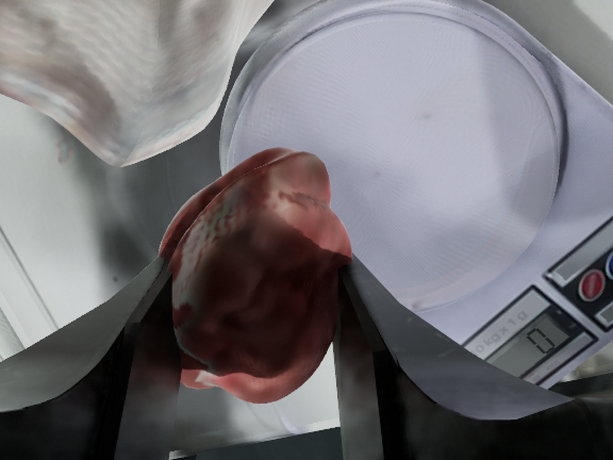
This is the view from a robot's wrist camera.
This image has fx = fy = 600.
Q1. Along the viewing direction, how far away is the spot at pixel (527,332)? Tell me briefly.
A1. The spot at pixel (527,332) lies at roughly 31.4cm from the camera.

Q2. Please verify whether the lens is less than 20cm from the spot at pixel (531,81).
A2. No

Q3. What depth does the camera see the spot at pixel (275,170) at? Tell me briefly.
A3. Seen from the camera, the spot at pixel (275,170) lies at a depth of 12.3cm.

